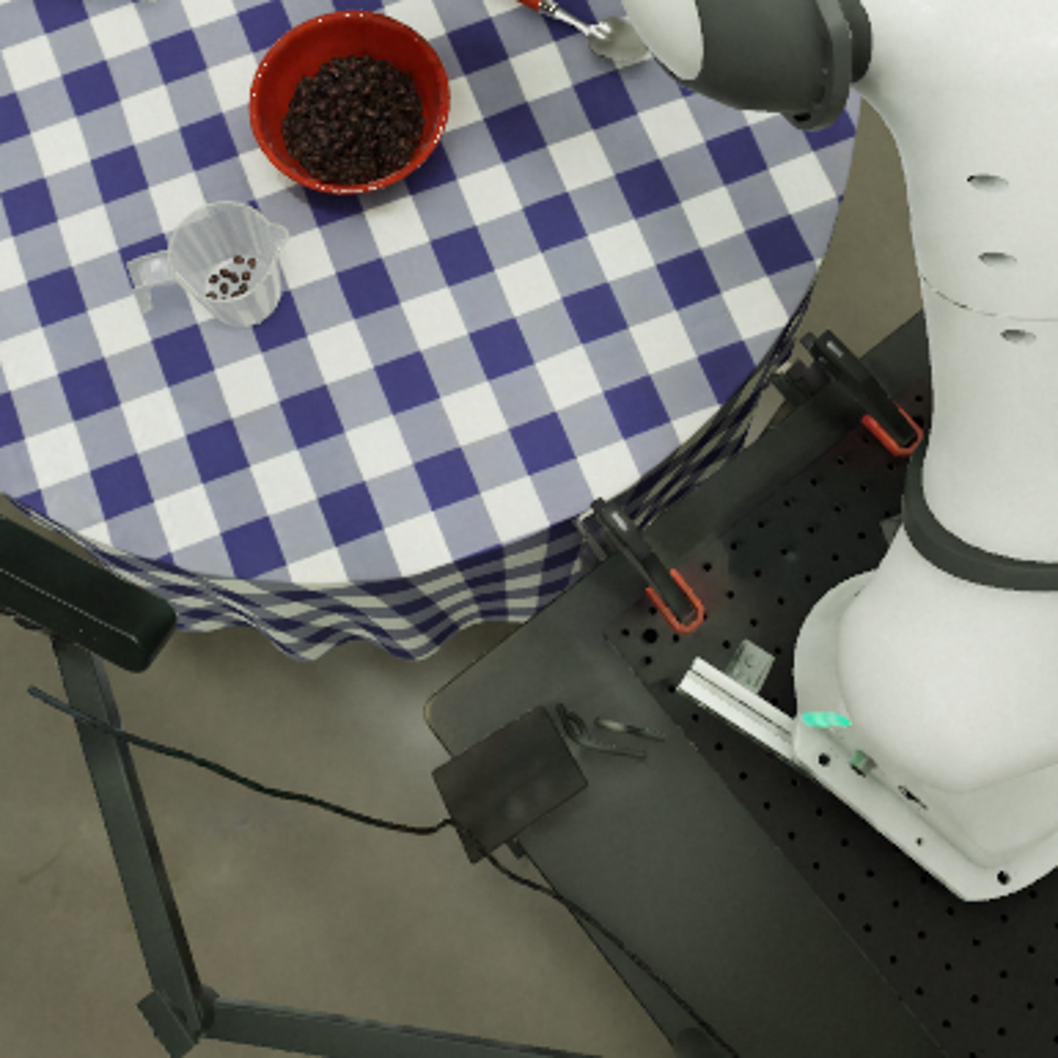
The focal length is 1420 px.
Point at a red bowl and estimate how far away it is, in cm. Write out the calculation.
Pixel: (320, 42)
Edge pixels: (248, 103), (450, 103)
Span in pixels = 450 - 248 = 202 px
True span ~ 16.5 cm
Depth = focal length * true span / span in pixels = 1420 * 16.5 / 202 = 116.0 cm
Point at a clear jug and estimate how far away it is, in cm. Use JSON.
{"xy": [226, 226], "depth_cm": 113.8}
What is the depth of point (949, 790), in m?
0.62
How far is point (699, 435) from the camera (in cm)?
114.7
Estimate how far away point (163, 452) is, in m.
1.15
